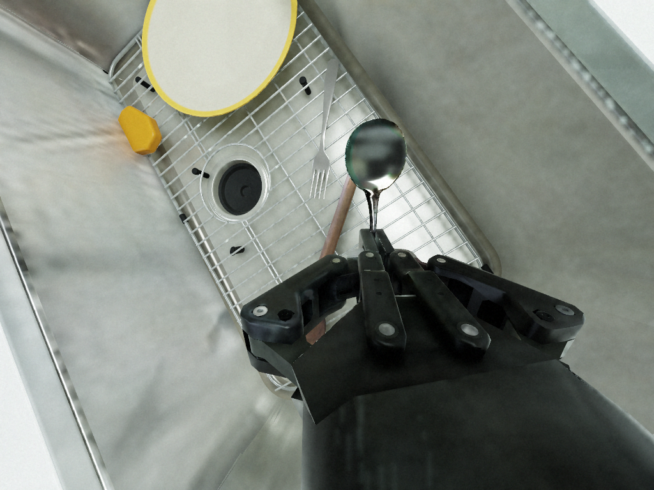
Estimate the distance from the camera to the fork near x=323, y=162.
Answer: 34.4 cm.
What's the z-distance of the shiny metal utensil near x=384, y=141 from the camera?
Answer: 15.3 cm.
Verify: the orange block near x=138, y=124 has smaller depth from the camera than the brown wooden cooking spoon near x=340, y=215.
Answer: No.
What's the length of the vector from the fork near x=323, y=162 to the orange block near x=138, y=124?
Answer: 33.0 cm.
